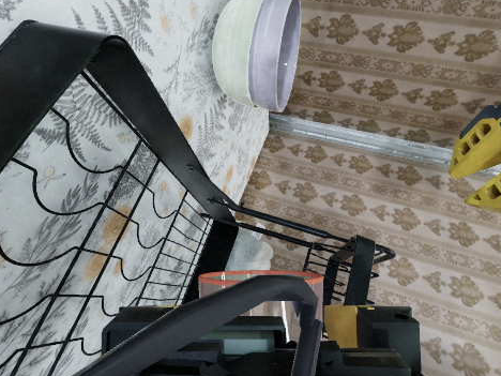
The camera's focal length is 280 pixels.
**In the wrist cam, what up/down offset separates the end effector's pointing axis from the light green bowl near <228, 57>?
(A) 250 millimeters up
(B) 250 millimeters down**
A

**The purple bowl near <267, 88>: lateral and vertical shift needed to align the TCP?
(A) 13 millimeters to the right, 214 millimeters down
(B) 13 millimeters to the right, 214 millimeters up**
B

**Camera-to-light green bowl near <228, 57> range?
(A) 343 millimeters
(B) 980 millimeters
(C) 580 millimeters
(D) 1656 millimeters**
A

**In which direction and by how much should the end effector translate sideways to align with the light green bowl near <228, 57>?
(A) 35 millimeters to the right
(B) 35 millimeters to the left**
B

